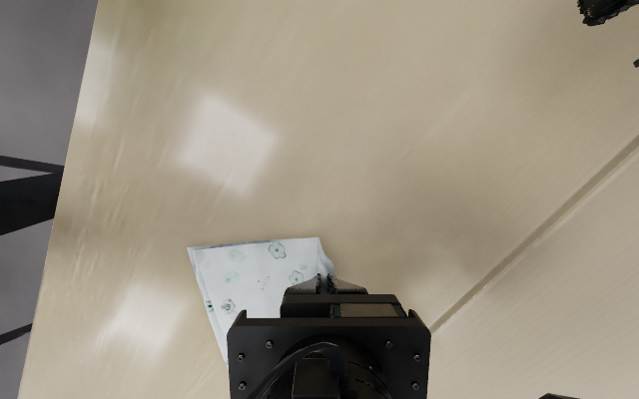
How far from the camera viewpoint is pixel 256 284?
201mm

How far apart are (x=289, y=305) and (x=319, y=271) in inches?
3.21

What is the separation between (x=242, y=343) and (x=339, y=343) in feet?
0.160

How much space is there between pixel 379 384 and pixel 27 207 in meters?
0.415

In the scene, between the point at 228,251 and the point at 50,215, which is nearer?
the point at 228,251

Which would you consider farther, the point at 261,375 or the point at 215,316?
the point at 215,316

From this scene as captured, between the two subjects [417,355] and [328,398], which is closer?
[328,398]

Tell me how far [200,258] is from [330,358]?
17.8 centimetres

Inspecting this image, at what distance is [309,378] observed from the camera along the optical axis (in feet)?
0.231

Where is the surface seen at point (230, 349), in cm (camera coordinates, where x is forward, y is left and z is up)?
(10.0, 4.5, -7.5)

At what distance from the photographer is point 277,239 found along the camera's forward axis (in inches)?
7.72

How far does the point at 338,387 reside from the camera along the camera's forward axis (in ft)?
0.224

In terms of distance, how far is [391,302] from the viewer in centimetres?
11.5

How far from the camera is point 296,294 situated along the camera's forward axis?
122 millimetres

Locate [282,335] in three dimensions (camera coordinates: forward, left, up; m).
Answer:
(0.099, 0.019, -0.068)

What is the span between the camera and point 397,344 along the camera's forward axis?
0.326 feet

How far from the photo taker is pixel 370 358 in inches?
3.68

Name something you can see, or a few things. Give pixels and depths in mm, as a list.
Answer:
- chair [28,165]: 416 mm
